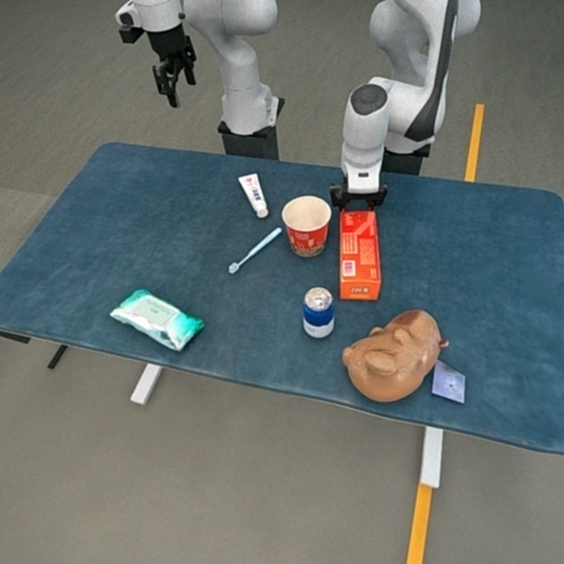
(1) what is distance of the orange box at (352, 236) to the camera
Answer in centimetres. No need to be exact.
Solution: 101 cm.
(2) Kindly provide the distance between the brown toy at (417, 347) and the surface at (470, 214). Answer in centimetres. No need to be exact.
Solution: 50 cm.
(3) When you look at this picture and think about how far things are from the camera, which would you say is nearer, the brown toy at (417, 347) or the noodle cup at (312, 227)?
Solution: The brown toy.
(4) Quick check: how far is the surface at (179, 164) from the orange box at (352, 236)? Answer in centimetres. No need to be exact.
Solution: 62 cm.
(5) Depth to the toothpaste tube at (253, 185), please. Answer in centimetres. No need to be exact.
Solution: 118 cm.
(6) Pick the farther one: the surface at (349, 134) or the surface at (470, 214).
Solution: The surface at (470, 214).
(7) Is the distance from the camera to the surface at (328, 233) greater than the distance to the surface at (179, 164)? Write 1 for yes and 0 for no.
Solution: 0
